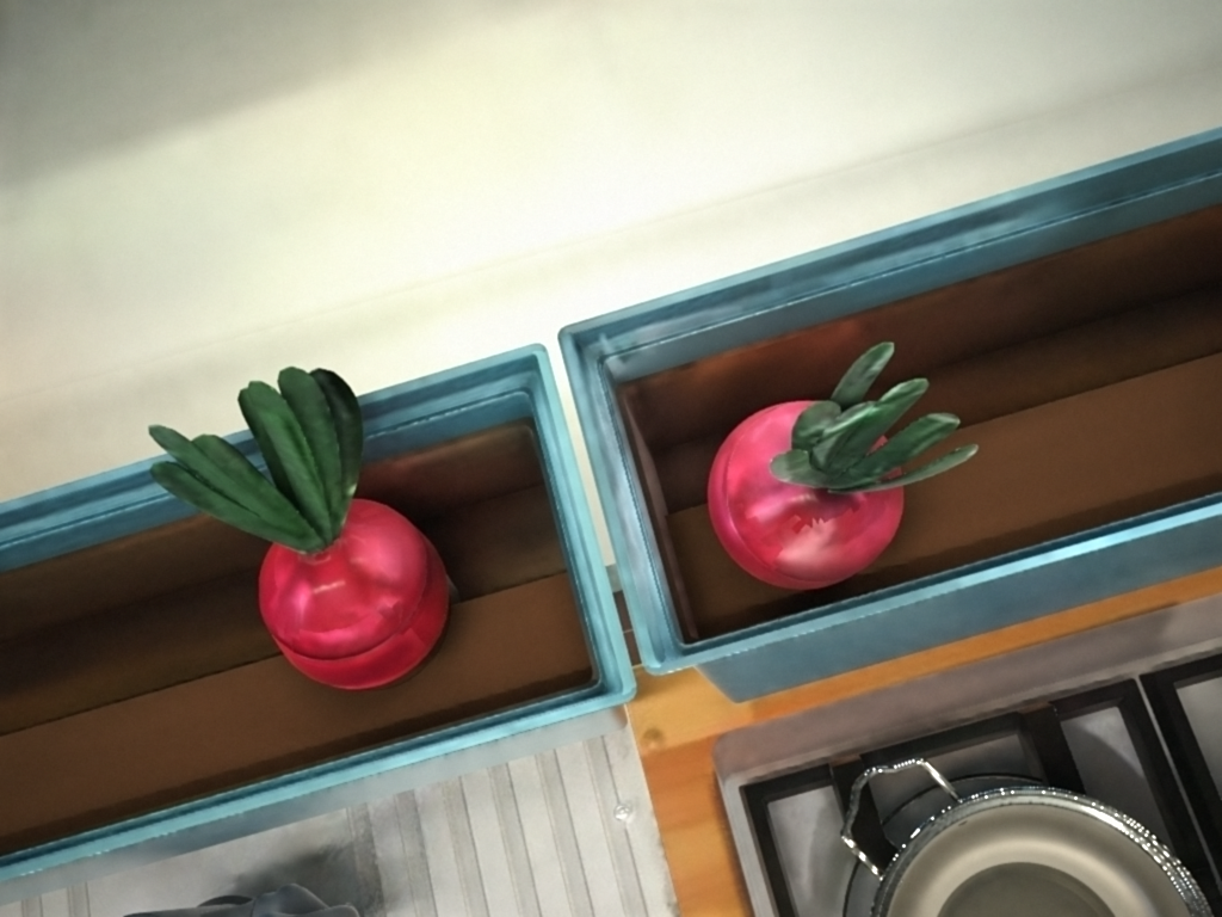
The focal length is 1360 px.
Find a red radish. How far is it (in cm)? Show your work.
Position in the image: (829, 504)
Edges: (777, 404), (888, 542)
Size in the image = √((888 - 777)² + (542 - 404)²) = 177 px
True size ≈ 4.5 cm
Distance from the camera = focal length × true size / size in the image = 1360 × 4.5 / 177 = 34.6 cm
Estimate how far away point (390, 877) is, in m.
0.490
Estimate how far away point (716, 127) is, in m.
1.249
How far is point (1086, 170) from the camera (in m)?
0.361
